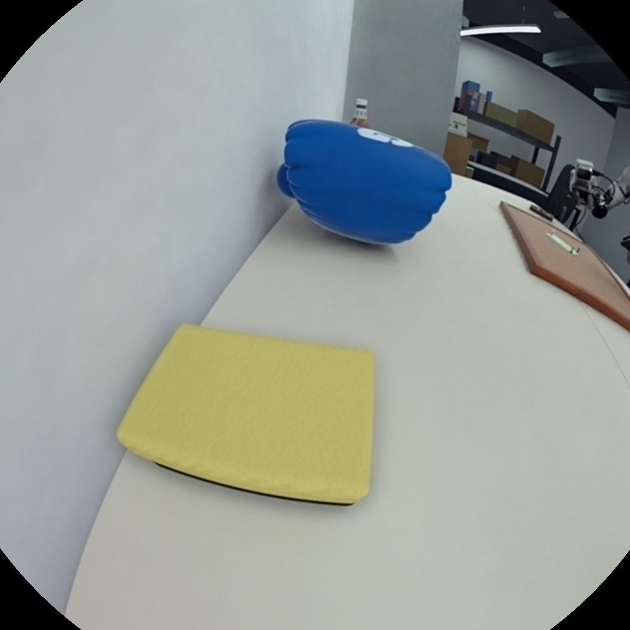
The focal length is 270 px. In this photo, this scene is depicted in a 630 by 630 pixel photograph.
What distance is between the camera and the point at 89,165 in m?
0.060

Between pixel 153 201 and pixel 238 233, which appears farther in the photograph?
pixel 238 233

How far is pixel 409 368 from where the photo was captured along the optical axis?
0.487ft

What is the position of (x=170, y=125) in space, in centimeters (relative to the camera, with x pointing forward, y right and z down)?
(9.4, -6.9, -9.1)

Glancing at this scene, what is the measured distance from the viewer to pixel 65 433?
0.064 meters

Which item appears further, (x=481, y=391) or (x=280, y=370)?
(x=481, y=391)

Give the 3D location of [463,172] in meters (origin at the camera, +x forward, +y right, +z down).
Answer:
(1.404, 0.968, -0.928)

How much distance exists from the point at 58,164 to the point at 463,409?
0.680ft

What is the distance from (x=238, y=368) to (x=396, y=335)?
0.339ft

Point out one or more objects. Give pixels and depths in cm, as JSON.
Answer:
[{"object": "yellow sponge", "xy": [265, 440], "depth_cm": 8.7}, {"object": "blue boxing glove", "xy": [324, 155], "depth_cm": 17.6}, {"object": "cork board", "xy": [571, 276], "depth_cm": 25.9}]

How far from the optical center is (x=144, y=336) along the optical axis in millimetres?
115

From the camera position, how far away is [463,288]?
0.716ft

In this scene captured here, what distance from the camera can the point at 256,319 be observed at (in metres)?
0.169

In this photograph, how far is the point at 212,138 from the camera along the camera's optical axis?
132 mm

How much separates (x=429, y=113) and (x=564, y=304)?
47.88 inches

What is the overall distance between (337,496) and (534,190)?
2.375 m

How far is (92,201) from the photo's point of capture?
68mm

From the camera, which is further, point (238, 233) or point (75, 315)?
point (238, 233)
